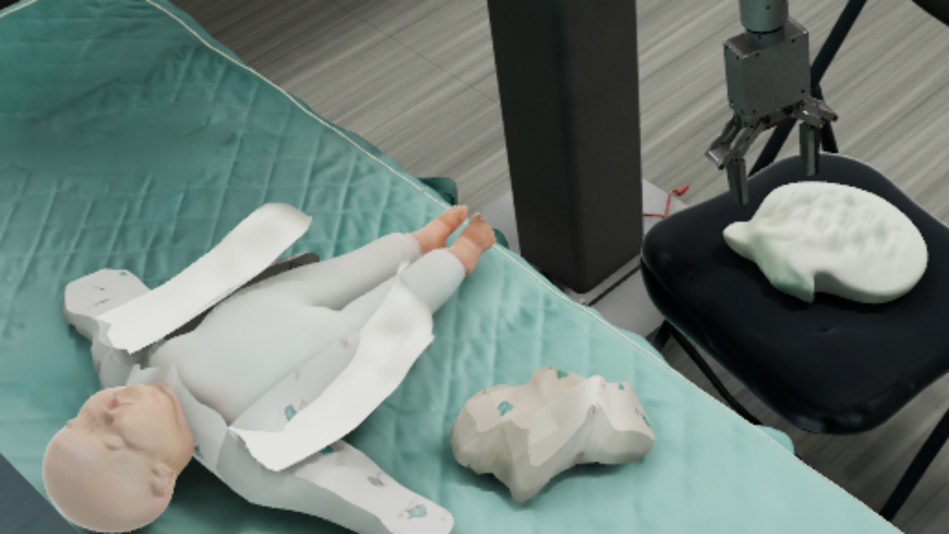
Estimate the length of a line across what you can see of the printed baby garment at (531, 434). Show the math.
Actual span ~ 17.7 cm
Endpoints: (457, 461), (636, 397)
Apparent span = sqrt((636 - 457)**2 + (461 - 397)**2) = 190 px
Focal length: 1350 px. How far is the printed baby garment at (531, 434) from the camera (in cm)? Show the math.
Distance = focal length * actual span / apparent span = 1350 * 17.7 / 190 = 125.8 cm
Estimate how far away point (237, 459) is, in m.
1.213
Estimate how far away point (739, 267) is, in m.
1.775
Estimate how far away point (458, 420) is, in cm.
126.5
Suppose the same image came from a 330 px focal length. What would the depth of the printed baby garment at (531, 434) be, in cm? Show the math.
Distance = focal length * actual span / apparent span = 330 * 17.7 / 190 = 30.7 cm
